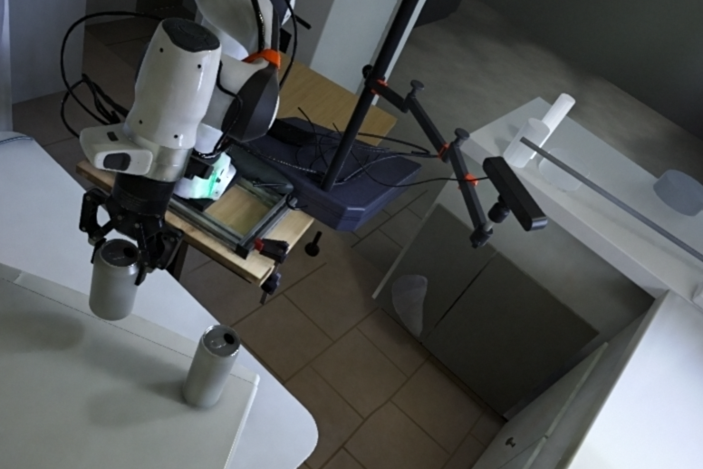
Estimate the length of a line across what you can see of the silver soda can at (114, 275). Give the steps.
Physical size ≈ 12.7 cm
Edges: (107, 320), (121, 238)
Size in pixels = √((121 - 107)² + (320 - 238)²) = 83 px
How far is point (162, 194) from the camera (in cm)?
74.3
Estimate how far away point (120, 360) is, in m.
0.904
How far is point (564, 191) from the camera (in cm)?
193.4
